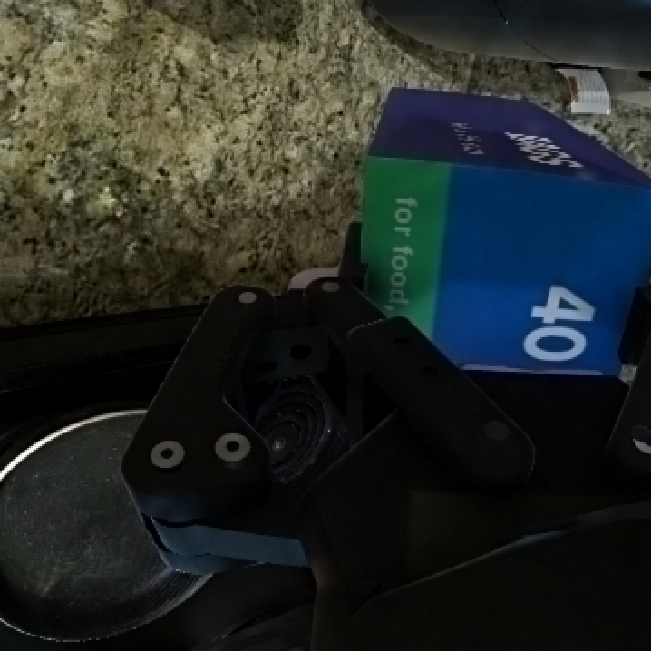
the surface at (62, 309) camera distance = 40.3 cm.
nearer of the black frying pan located at (55, 579) and the surface at (448, 185) = The surface at (448, 185).
the surface at (218, 432) camera range = 8.2 cm.
further back: the surface at (349, 196) or the surface at (185, 450) = The surface at (349, 196).
farthest of the surface at (332, 537) and the surface at (252, 127) = The surface at (252, 127).
the black frying pan located at (55, 579) to the surface at (349, 196) straight line = 49.7 cm.
Euclidean the surface at (448, 185)–the surface at (218, 432) = 7.6 cm.
